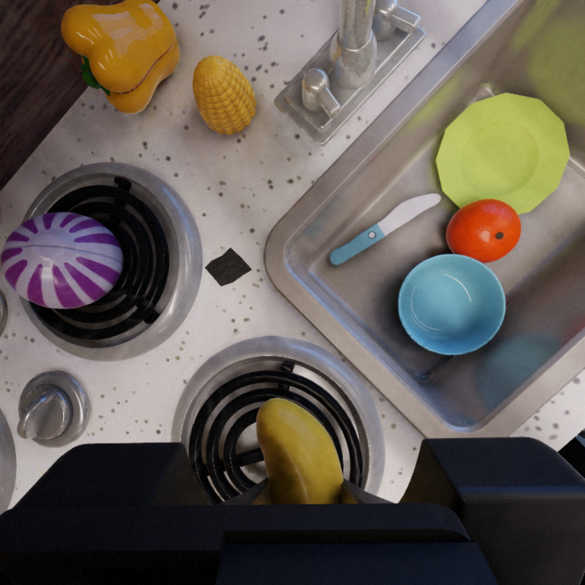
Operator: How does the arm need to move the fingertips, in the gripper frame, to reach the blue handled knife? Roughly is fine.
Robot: right by 8 cm; up by 11 cm; forward by 16 cm
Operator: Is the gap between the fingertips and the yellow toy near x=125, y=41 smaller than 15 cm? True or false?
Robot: false
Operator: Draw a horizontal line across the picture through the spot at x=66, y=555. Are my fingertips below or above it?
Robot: above
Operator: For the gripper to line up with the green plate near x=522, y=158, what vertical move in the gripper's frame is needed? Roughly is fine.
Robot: up by 16 cm
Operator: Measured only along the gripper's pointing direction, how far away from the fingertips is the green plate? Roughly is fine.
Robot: 16 cm
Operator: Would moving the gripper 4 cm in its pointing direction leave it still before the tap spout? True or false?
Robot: true
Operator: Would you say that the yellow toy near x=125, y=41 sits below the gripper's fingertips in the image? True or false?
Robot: false
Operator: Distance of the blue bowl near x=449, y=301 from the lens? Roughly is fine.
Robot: 25 cm
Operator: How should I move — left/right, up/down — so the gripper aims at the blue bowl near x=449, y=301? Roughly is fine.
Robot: right by 13 cm; up by 5 cm
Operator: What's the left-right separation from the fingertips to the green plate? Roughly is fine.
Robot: right by 18 cm
